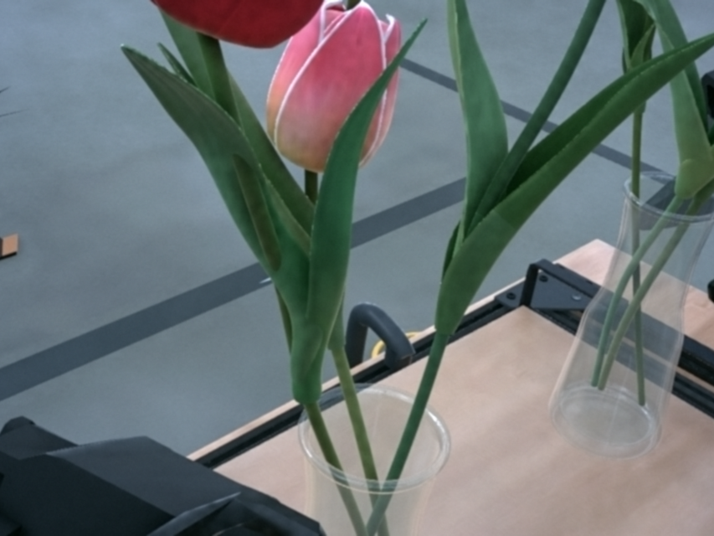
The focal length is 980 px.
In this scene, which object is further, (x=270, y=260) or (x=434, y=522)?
(x=434, y=522)

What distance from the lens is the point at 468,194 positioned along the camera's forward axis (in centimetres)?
28.0

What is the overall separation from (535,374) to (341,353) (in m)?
0.282

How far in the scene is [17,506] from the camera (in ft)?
0.568

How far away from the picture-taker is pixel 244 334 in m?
2.151

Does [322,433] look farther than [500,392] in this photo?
No

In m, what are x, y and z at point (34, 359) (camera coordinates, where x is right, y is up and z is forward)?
(-0.664, -0.189, 2.003)

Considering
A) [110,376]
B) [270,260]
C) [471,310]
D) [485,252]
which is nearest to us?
[270,260]

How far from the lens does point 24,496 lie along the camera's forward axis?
0.173 meters

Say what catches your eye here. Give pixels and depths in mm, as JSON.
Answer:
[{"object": "tulip flower", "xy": [317, 284], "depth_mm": 220}, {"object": "clear vase", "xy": [627, 345], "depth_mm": 465}]

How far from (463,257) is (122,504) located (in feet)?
0.454

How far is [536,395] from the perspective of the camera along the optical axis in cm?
53.7

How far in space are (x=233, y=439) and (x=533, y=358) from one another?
240 millimetres

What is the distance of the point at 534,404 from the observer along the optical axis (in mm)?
531

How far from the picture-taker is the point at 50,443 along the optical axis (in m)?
0.182

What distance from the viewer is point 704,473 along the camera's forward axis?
0.498m

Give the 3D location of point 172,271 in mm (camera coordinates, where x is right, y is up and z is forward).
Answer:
(-443, -9, 2333)

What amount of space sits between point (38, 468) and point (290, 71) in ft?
0.393
